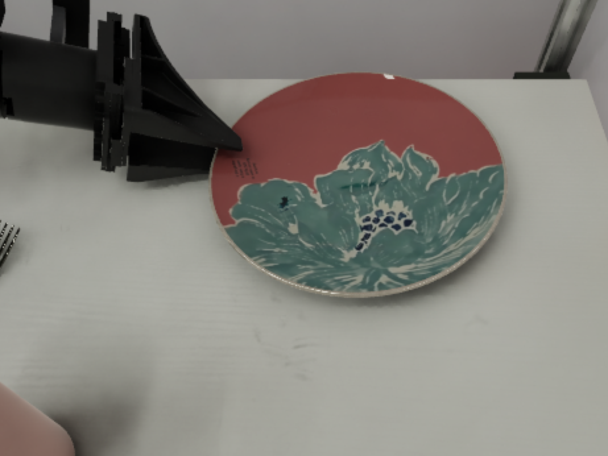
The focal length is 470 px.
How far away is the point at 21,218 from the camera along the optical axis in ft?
1.249

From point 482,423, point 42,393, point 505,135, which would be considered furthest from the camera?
point 505,135

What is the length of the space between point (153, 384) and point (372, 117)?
26.6 cm

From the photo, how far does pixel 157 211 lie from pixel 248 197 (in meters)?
0.075

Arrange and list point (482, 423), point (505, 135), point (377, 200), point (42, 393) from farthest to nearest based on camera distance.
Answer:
1. point (505, 135)
2. point (377, 200)
3. point (42, 393)
4. point (482, 423)

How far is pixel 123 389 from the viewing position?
291 millimetres

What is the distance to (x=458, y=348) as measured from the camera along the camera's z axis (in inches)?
11.26

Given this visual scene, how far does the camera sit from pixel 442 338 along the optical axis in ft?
0.955

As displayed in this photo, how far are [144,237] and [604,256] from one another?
0.328 meters

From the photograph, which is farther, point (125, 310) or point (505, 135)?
point (505, 135)

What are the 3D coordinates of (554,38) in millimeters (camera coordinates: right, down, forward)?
(233, -176, 442)

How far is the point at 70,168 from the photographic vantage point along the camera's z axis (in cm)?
40.9

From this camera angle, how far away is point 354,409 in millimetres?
270

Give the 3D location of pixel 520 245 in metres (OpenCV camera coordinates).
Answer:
(0.152, 0.013, 0.325)

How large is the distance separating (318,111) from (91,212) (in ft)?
0.660

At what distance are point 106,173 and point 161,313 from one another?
148 millimetres

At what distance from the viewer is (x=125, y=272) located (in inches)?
13.46

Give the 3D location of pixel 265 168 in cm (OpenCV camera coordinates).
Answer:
(-3.0, -4.7, 37.7)

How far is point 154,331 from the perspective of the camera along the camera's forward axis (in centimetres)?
31.2

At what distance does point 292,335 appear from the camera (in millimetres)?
301

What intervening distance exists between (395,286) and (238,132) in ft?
0.604

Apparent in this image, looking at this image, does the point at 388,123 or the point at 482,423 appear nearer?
the point at 482,423

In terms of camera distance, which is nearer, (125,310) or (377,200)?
(125,310)
